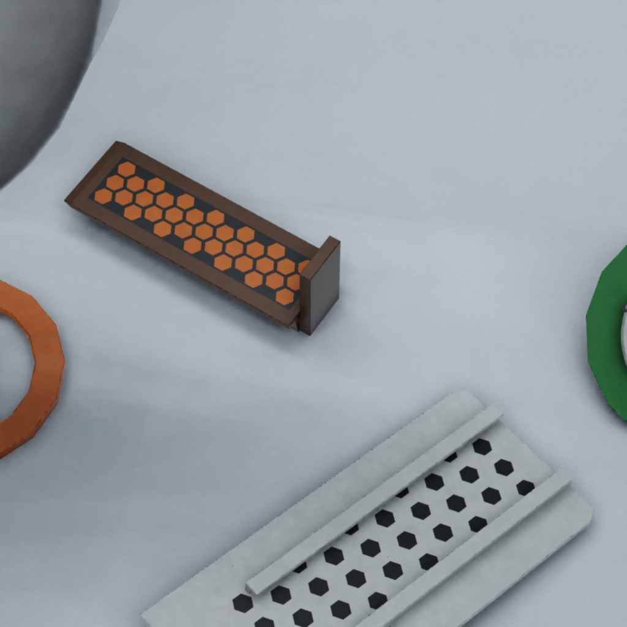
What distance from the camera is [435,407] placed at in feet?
2.499

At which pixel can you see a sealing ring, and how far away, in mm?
(26,417), 764 mm

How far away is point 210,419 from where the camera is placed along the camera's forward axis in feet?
2.525

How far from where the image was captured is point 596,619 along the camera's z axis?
724 millimetres

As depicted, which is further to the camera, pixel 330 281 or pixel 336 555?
pixel 330 281

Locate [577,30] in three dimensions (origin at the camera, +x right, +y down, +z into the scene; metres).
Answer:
(0.118, -0.127, 0.873)

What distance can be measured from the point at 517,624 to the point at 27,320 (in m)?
0.231

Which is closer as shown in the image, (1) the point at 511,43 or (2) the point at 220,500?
(2) the point at 220,500

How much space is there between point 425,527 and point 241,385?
3.95 inches

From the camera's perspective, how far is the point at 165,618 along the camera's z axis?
0.693 metres

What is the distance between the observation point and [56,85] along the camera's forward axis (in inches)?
11.31

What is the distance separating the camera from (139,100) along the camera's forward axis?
85.3cm

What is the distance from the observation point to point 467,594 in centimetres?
71.3

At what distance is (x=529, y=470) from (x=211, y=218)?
0.168 m

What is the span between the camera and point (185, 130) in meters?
0.844

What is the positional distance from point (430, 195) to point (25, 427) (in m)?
0.198

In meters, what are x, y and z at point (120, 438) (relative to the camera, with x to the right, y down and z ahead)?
(-0.075, 0.049, 0.765)

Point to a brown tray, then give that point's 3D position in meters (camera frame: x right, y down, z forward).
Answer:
(145, 218), at (-0.069, -0.039, 0.802)

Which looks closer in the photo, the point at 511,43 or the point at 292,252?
the point at 292,252
